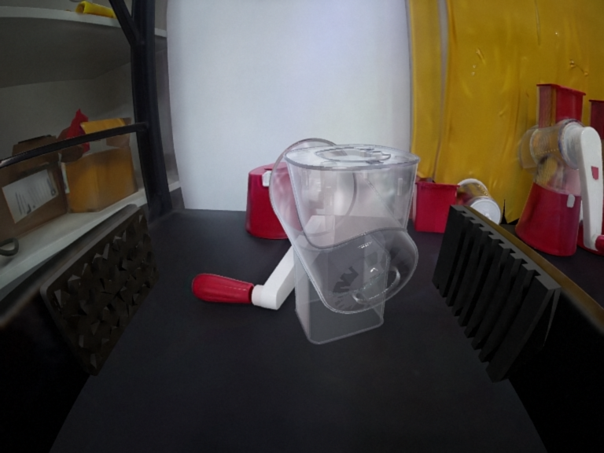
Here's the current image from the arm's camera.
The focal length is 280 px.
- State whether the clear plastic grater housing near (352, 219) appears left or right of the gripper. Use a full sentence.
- Measured against the claw, the clear plastic grater housing near (352, 219) lies right.
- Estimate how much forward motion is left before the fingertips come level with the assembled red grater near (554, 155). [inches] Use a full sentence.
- Along the gripper's pointing direction, the assembled red grater near (554, 155) lies ahead of the fingertips by 8.1 inches.
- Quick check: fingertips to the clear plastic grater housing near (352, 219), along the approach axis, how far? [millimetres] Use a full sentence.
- The forward distance from the fingertips along the gripper's pointing direction to the clear plastic grater housing near (352, 219) is 68 millimetres.
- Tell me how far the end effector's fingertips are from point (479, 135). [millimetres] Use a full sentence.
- From the end effector fingertips to point (479, 135) it is 432 millimetres.
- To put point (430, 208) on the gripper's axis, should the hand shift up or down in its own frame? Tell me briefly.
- The gripper should go down.
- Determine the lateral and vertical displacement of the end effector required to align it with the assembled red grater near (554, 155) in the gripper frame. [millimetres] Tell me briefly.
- Move the gripper 337 millimetres right and 15 millimetres up.
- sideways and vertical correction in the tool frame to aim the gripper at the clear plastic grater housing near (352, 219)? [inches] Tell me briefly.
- The gripper should go 1.1 inches right and 0.8 inches down.
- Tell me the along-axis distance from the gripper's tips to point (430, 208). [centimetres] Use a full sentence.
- The fingertips would come level with point (430, 208) after a forward move of 28.2 centimetres.
